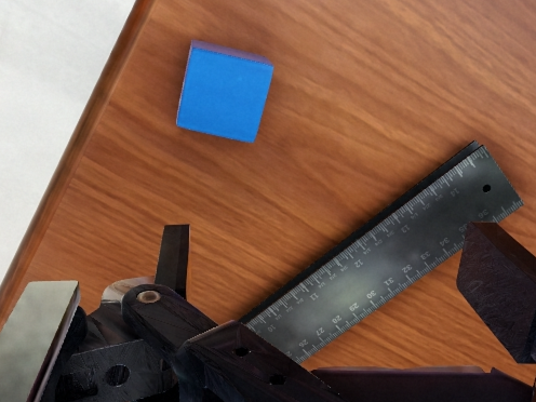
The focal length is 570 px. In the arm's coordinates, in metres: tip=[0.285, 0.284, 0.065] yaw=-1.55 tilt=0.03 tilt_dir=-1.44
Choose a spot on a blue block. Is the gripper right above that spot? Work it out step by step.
Blue block: pixel (223, 81)
Spot straight below the gripper: (279, 158)
Gap right in the picture ~ -0.026 m
Gap up in the picture ~ 0.038 m
Picture right, in the arm's axes = (cos(yaw), sin(yaw)) = (cos(-1.55), sin(-1.55)) = (0.021, -1.000)
Picture up, in the arm's axes = (-sin(yaw), cos(yaw)) = (1.000, 0.021)
Move = gap right * picture right + gap up * picture up = -0.026 * (0.021, -1.000) + 0.038 * (1.000, 0.021) = (0.037, 0.027) m
Target = tip + move = (0.285, 0.284) + (0.037, 0.027) = (0.322, 0.311) m
Distance to move = sqrt(0.037**2 + 0.027**2) = 0.046 m
Lined up (within 0.02 m)? 0.046 >= 0.02, so no
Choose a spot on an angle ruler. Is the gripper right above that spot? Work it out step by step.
Angle ruler: pixel (299, 335)
Spot straight below the gripper: (279, 158)
Gap right in the picture ~ 0.012 m
Gap up in the picture ~ -0.084 m
Picture right, in the arm's axes = (cos(yaw), sin(yaw)) = (cos(-1.55), sin(-1.55)) = (0.021, -1.000)
Picture up, in the arm's axes = (-sin(yaw), cos(yaw)) = (1.000, 0.021)
Move = gap right * picture right + gap up * picture up = 0.012 * (0.021, -1.000) + (-0.084) * (1.000, 0.021) = (-0.084, -0.014) m
Target = tip + move = (0.285, 0.284) + (-0.084, -0.014) = (0.201, 0.270) m
Distance to move = sqrt((-0.084)**2 + (-0.014)**2) = 0.085 m
Lined up (within 0.02 m)? 0.085 >= 0.02, so no
